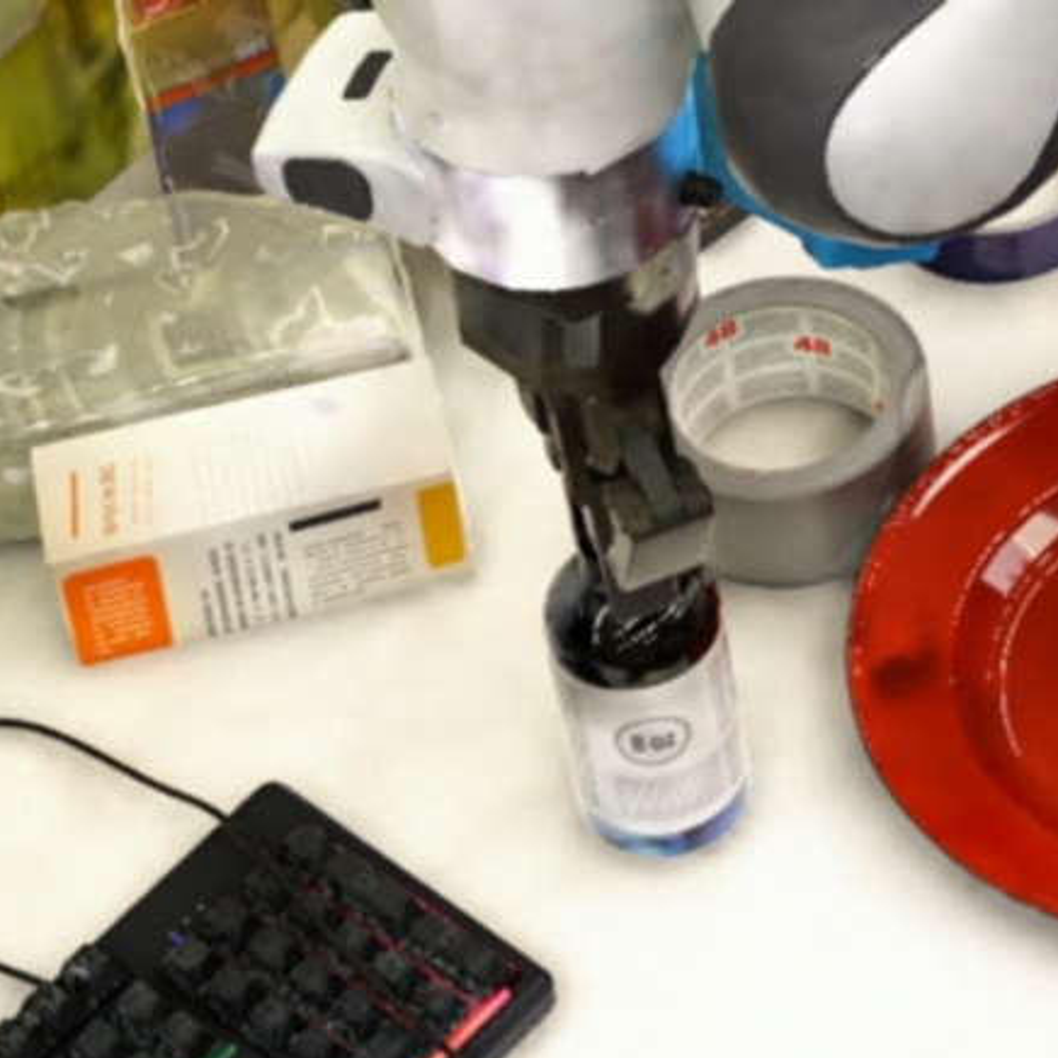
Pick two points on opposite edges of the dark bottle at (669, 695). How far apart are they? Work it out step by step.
Physical size ~ 5.8 cm
Edges: (560, 714), (734, 685)
Size in pixels = sqrt((734 - 560)**2 + (714 - 685)**2) = 176 px
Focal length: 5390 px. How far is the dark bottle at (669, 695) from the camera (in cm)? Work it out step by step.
Depth = focal length * physical size / size in pixels = 5390 * 5.8 / 176 = 177.6 cm
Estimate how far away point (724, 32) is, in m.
1.45
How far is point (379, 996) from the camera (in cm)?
175.7
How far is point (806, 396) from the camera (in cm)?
192.1
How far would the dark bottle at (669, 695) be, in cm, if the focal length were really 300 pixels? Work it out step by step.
Depth = focal length * physical size / size in pixels = 300 * 5.8 / 176 = 9.9 cm
